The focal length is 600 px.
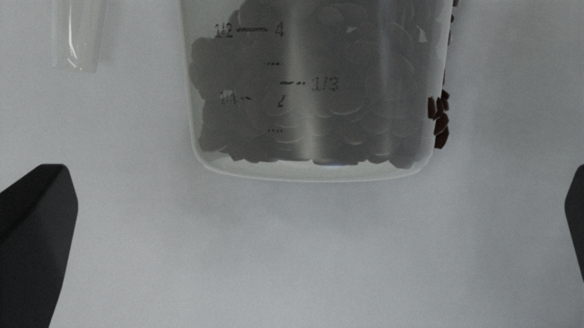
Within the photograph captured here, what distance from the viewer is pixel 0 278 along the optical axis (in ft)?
0.265

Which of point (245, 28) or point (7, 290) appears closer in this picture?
point (7, 290)

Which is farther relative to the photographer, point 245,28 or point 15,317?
point 245,28

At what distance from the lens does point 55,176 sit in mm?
96

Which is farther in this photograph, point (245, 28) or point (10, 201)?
point (245, 28)

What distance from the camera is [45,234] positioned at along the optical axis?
9.2cm

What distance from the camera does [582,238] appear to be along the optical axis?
0.327ft

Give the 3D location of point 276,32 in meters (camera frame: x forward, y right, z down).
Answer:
(0.133, -0.003, -0.029)

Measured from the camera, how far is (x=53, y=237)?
0.313 feet

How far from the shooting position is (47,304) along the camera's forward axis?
0.309ft

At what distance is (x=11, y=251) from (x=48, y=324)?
0.018 meters

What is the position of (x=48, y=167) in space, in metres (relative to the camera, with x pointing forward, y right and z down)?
(0.098, -0.040, 0.001)

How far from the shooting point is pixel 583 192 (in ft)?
0.326

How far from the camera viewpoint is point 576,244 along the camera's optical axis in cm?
10.2
